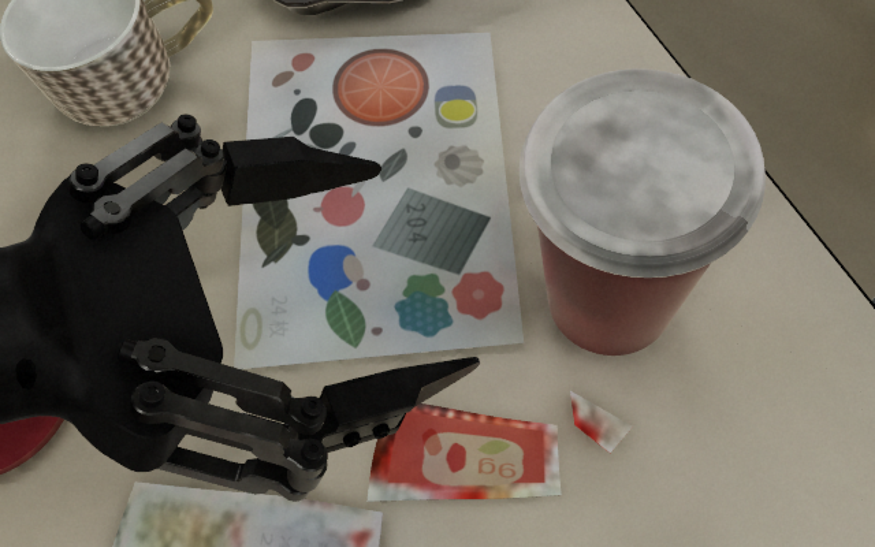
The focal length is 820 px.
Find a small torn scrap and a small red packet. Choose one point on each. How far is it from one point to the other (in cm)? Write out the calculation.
Small torn scrap: at (589, 423), depth ≈ 38.4 cm
Small red packet: at (505, 462), depth ≈ 37.8 cm
Gap in the image plane ≈ 4.4 cm
Depth gap = 38.4 - 37.8 = 0.6 cm
Distance = √(gap in the image plane² + depth gap²) = √(4.4² + 0.6²) = 4.4 cm
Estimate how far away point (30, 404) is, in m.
0.22
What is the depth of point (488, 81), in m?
0.48
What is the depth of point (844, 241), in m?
0.77
